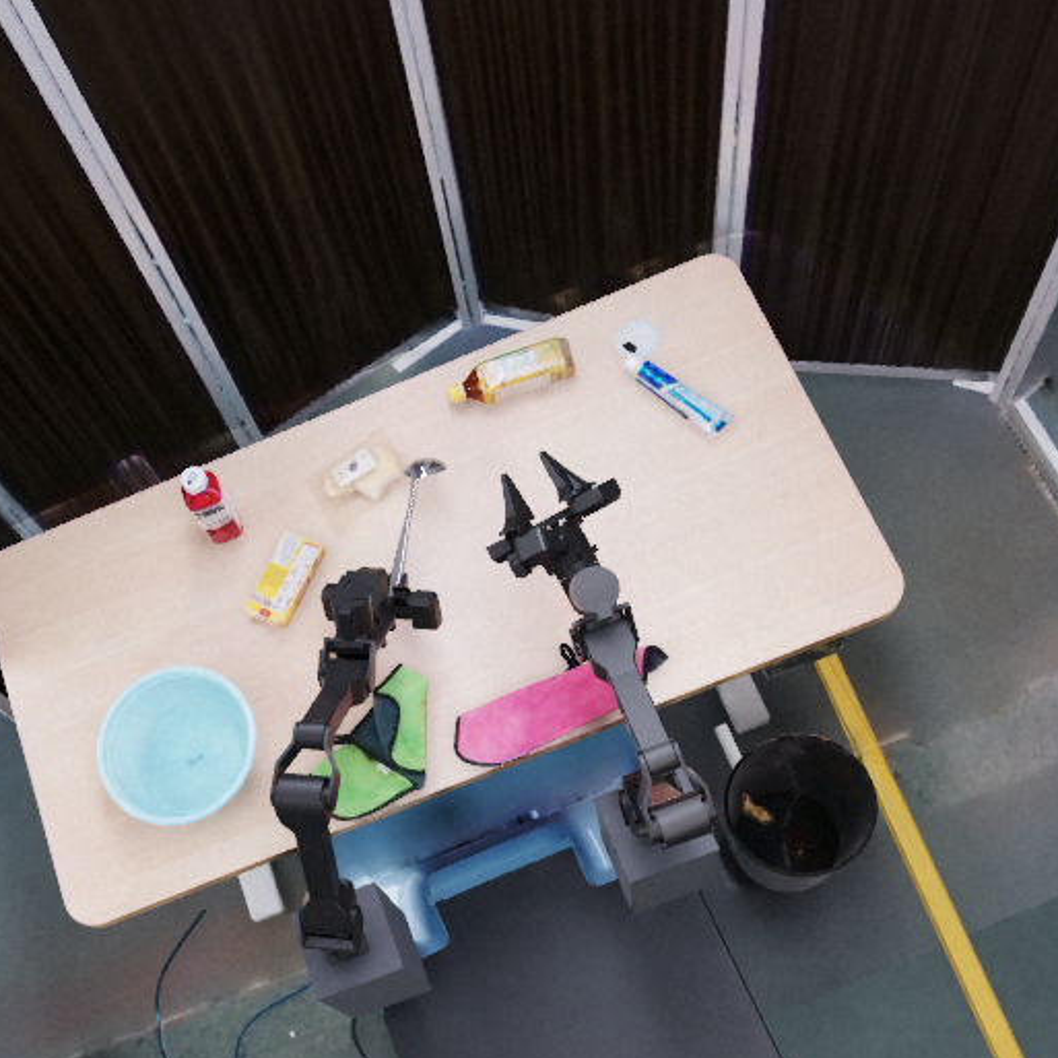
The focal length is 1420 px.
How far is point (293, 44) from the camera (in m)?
2.287
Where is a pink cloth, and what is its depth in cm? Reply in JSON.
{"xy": [549, 714], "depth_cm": 218.0}
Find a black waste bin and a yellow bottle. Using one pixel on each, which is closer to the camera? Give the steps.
Black waste bin: at (795, 807), depth ~ 275.3 cm
Yellow bottle: at (529, 364), depth ~ 232.2 cm
Compare the depths: 232.2 < 275.3
Answer: yellow bottle
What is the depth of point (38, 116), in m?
2.135
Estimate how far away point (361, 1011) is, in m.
2.369
